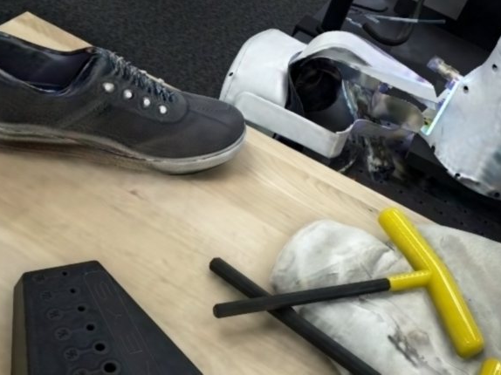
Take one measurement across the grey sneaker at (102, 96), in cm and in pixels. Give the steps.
True size ~ 8.5 cm
Endpoints: (91, 160), (110, 51)
Apparent size = sqrt((110 - 91)**2 + (160 - 51)**2) = 111 px
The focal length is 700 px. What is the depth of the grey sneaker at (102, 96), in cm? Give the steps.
Depth = focal length * true size / apparent size = 700 * 8.5 / 111 = 53.6 cm
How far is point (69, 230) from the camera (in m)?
0.493
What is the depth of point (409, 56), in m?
1.087
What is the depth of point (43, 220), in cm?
49.3
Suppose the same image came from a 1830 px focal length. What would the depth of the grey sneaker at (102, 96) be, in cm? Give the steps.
Depth = focal length * true size / apparent size = 1830 * 8.5 / 111 = 140.1 cm
